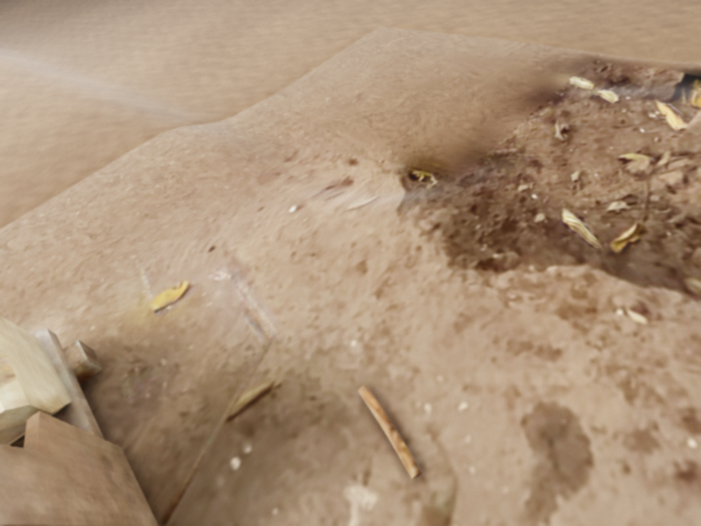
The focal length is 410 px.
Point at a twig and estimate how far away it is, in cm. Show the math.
Pixel: (414, 473)
Endpoints: (362, 386), (417, 476)
Span in pixels = sqrt((417 - 362)**2 + (476 - 386)**2) = 105 px
Actual span ~ 8.3 cm
Depth = focal length * actual span / span in pixels = 410 * 8.3 / 105 = 32.4 cm
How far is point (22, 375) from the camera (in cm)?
32.0
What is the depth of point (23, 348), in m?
0.359
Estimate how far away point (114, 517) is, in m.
0.271
